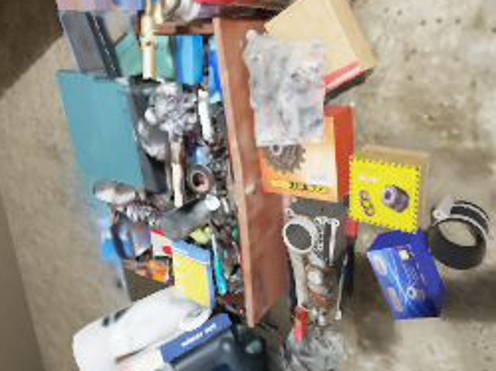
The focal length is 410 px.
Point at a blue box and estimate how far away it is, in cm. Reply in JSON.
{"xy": [411, 276], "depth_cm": 73.4}
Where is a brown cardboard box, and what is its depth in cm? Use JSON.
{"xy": [328, 24], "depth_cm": 64.8}
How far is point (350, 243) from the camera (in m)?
0.855
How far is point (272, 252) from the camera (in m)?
0.908
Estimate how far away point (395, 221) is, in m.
0.703
